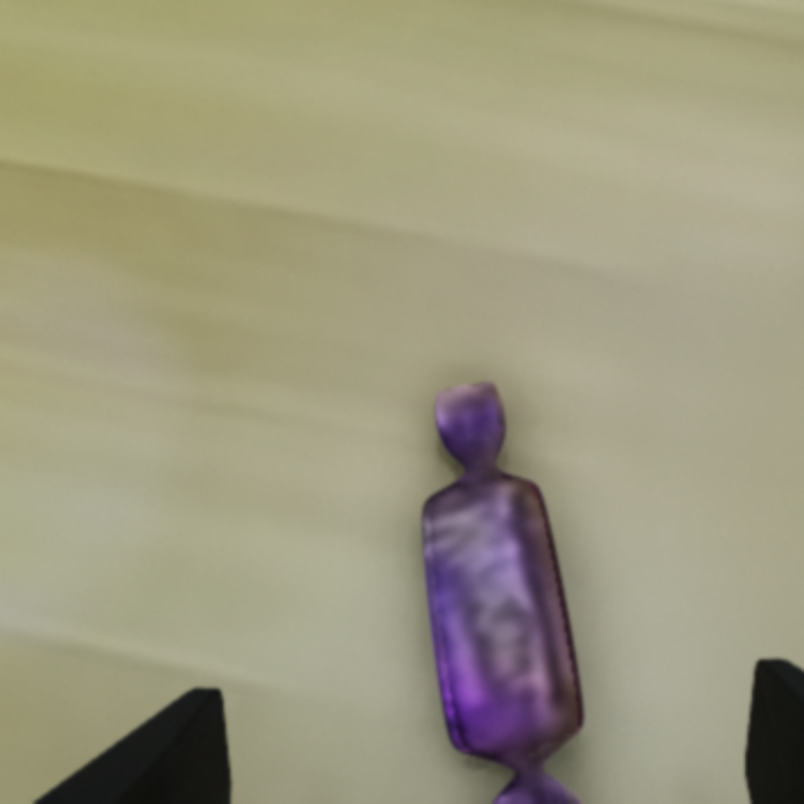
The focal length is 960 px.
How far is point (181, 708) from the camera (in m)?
0.09
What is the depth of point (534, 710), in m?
0.15
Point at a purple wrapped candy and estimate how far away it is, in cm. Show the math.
Position in the image: (522, 683)
Opposite edges: (429, 609), (564, 586)
Size in pixels = √((564 - 429)² + (609 - 586)²) = 137 px
True size ≈ 2.3 cm
Depth = focal length · true size / size in pixels = 960 · 2.3 / 137 = 16.1 cm
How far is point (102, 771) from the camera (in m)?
0.07
